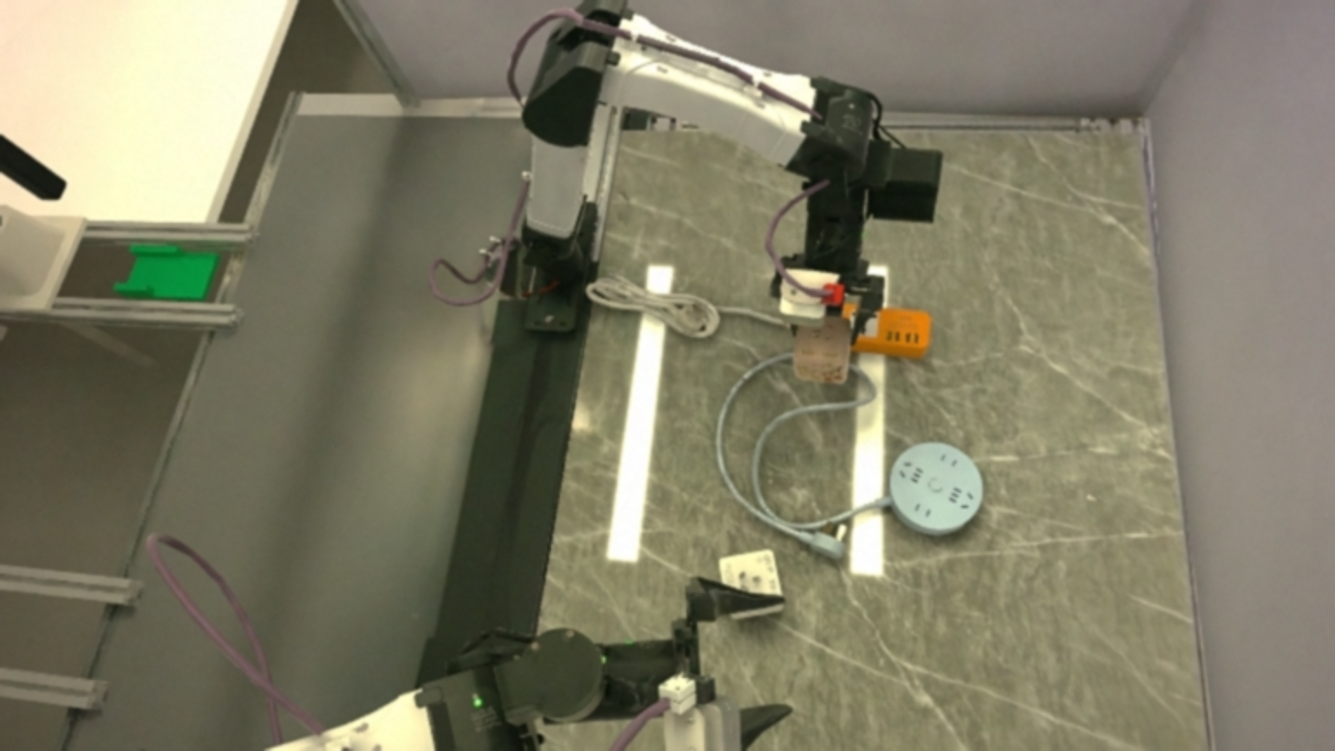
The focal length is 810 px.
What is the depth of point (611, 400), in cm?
104.0
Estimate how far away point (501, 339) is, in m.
1.09
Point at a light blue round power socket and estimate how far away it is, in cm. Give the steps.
Pixel: (925, 482)
Edge pixels: (893, 466), (975, 510)
Apparent span = √((975 − 893)² + (510 − 466)²) = 93 px
Physical span ≈ 9.9 cm
Distance = focal length × physical span / apparent span = 810 × 9.9 / 93 = 86.2 cm
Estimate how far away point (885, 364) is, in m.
1.01
